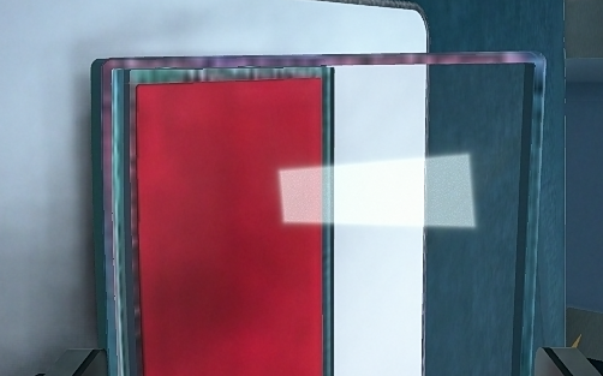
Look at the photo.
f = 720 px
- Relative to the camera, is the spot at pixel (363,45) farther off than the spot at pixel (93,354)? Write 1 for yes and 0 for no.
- 1
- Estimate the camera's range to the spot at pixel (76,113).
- 14.7 centimeters
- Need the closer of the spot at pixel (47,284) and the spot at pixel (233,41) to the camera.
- the spot at pixel (47,284)
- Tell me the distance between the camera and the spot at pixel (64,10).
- 14.3 centimeters
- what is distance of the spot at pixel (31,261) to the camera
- 14.3 centimeters
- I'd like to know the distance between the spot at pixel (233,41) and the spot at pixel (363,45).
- 6.1 centimeters
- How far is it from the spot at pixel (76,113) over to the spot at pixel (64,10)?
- 2.0 centimeters
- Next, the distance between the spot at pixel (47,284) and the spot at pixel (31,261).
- 0.6 centimeters
